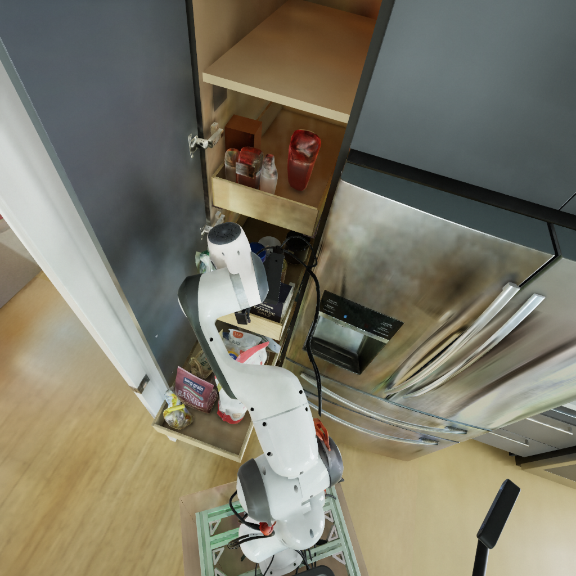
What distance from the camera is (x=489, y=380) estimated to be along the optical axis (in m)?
1.048

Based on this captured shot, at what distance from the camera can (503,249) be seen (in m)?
0.668

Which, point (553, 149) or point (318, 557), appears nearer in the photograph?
point (553, 149)

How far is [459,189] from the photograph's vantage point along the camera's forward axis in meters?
0.739

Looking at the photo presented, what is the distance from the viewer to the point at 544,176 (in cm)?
65.5

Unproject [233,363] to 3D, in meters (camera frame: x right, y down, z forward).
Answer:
(-0.101, 0.141, 0.617)

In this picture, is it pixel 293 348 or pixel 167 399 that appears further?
pixel 293 348

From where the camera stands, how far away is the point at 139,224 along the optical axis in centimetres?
72.2

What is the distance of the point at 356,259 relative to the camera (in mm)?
838

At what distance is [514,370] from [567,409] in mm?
884

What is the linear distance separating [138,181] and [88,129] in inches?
6.36

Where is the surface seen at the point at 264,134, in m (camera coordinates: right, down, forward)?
(-0.091, -0.595, 1.280)

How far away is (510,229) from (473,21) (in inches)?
14.70

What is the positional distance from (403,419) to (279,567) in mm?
759

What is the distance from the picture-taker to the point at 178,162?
785mm

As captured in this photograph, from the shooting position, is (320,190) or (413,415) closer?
(320,190)

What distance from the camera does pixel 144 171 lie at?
0.677 m

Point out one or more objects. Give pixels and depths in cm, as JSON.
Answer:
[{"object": "fridge", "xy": [397, 314], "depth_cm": 93.2}, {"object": "small translucent container", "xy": [267, 167], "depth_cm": 94.5}]
